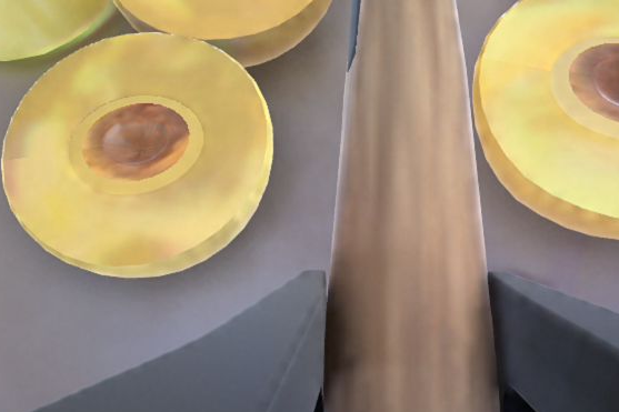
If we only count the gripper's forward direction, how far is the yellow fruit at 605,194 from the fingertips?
0.062 m forward.
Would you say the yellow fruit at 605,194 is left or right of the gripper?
Easy: right.
